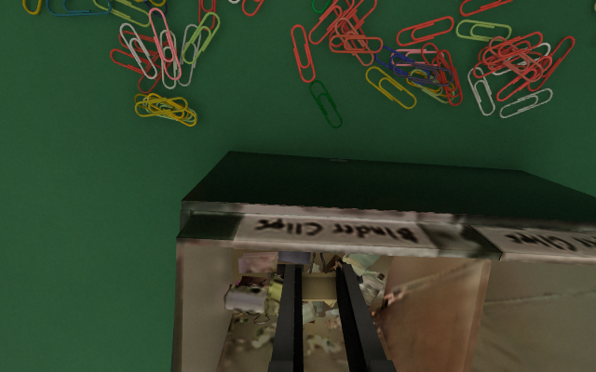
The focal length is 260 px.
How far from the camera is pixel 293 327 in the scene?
87 millimetres

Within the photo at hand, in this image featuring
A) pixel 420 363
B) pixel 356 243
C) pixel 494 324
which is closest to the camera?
pixel 356 243

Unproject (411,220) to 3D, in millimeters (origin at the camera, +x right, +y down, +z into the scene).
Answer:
(41, 13, 94)

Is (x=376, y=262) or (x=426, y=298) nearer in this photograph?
(x=426, y=298)

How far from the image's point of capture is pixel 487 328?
160mm

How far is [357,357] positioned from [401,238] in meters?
0.038

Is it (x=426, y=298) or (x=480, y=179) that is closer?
(x=426, y=298)

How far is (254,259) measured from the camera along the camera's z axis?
0.429 feet

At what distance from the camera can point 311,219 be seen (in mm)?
90

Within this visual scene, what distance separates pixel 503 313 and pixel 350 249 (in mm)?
146

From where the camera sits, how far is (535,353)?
0.443 feet

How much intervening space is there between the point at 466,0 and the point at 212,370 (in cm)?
21.2

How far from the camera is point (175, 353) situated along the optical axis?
82 mm

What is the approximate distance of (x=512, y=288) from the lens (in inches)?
5.95

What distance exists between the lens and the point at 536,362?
0.134m

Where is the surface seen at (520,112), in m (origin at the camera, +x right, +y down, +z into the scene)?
(0.122, -0.041, 0.142)

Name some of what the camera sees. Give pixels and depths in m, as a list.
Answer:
- purple paper clip (412, 77): 0.131 m
- red paper clip (449, 17): 0.126 m
- gold binder clip (316, 288): 0.116 m

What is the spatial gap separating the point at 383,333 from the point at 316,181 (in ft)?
0.343
